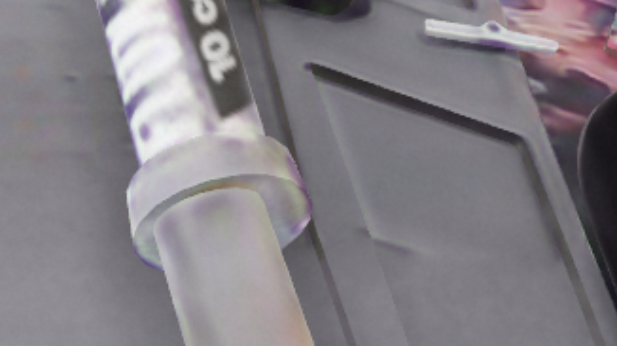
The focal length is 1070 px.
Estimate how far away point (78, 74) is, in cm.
18.1
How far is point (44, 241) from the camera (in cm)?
16.4
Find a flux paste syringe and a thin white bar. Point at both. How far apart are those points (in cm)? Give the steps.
Flux paste syringe: at (214, 159), depth ≈ 12.6 cm
Thin white bar: at (542, 46), depth ≈ 20.7 cm
Offset across the image ≈ 6.3 cm
Depth offset = 20.7 − 12.6 = 8.1 cm
Total distance = √(offset across the image² + depth offset²) = √(6.3² + 8.1²) = 10.3 cm
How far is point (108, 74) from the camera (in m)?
0.182
